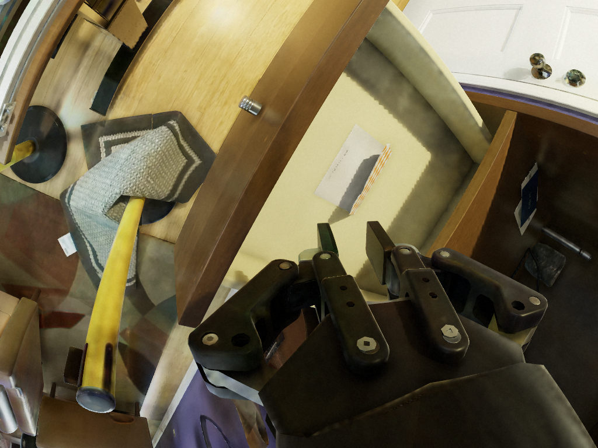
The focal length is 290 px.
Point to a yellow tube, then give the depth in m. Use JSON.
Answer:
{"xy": [97, 347], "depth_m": 0.361}

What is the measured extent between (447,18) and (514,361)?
1.401 metres

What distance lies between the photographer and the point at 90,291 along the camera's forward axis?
1.210 m

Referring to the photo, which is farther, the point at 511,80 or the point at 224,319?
the point at 511,80

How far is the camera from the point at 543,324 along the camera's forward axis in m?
0.401

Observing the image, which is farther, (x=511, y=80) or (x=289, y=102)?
(x=511, y=80)

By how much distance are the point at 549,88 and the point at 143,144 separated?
1.351 m

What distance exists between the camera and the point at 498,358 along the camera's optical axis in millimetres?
64

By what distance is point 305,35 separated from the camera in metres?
0.207

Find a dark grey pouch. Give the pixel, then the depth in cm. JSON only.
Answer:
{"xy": [557, 260], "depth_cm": 38.4}

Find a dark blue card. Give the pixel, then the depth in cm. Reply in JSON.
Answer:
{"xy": [528, 189], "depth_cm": 31.7}

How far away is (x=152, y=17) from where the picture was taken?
0.730 m

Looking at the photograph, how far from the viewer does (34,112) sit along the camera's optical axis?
29.80 inches

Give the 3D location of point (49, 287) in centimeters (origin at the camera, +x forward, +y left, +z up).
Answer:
(109.7, 132.7, -34.1)

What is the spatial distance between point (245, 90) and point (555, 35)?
1204 mm

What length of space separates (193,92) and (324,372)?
122.8 centimetres

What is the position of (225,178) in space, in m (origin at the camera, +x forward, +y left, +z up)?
(0.227, 0.060, 0.037)

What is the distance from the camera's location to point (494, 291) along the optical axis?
0.094 metres

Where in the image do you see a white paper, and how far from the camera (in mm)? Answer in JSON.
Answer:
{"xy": [358, 172], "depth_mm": 335}

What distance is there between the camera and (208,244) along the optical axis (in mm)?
203

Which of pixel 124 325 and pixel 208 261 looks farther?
pixel 124 325
